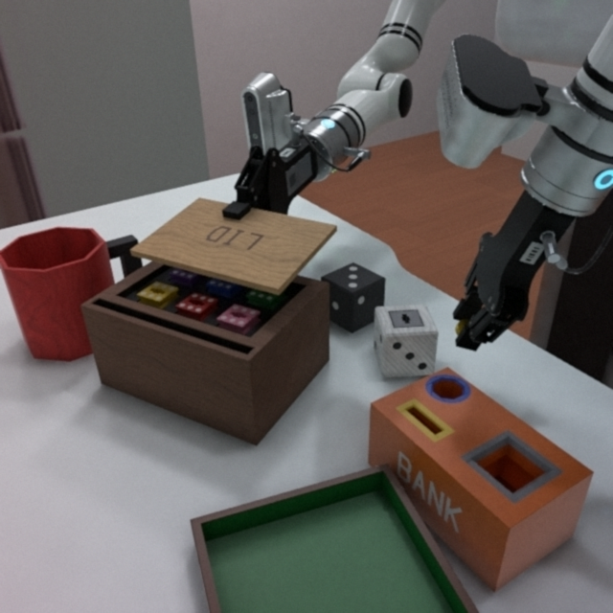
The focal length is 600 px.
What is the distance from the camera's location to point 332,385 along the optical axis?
53.4cm

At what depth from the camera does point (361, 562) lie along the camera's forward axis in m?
0.377

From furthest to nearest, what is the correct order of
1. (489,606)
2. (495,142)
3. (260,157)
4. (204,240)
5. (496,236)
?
(260,157) → (204,240) → (496,236) → (489,606) → (495,142)

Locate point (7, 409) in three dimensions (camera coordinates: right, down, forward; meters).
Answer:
(-0.258, 0.089, 0.518)

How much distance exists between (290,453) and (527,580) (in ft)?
0.607

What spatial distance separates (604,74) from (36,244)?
50.9cm

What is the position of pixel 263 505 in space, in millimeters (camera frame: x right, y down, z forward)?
(-28, 131, 394)

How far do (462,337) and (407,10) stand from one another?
19.09 inches

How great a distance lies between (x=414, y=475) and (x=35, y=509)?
0.267 metres

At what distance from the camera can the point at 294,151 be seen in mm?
605

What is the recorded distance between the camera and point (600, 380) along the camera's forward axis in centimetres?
86.2

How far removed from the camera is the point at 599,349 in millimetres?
846

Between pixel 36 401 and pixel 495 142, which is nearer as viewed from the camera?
pixel 495 142

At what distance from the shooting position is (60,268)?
528 millimetres

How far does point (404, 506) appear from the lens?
390mm

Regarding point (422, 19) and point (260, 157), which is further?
point (422, 19)

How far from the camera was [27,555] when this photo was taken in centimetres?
39.5
